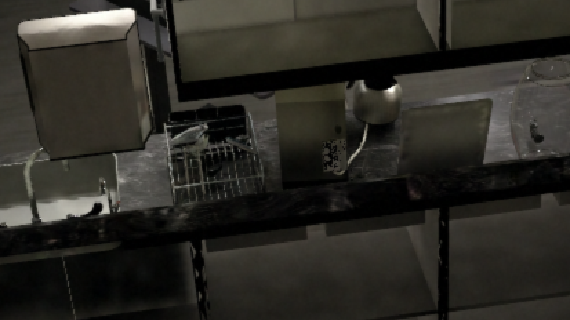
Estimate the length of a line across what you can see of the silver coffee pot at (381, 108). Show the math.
Actual span ≈ 16.1 cm
Edge pixels: (353, 100), (401, 100)
Span in pixels = 401 − 353 = 48 px
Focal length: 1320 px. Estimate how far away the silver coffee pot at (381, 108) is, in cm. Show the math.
Depth = focal length × actual span ÷ span in pixels = 1320 × 16.1 ÷ 48 = 442.8 cm
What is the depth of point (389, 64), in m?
3.868
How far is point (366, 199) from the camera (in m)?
4.152
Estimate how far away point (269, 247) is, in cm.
479.4
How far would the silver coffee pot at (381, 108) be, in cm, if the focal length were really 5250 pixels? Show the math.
Depth = focal length × actual span ÷ span in pixels = 5250 × 16.1 ÷ 48 = 1760.9 cm
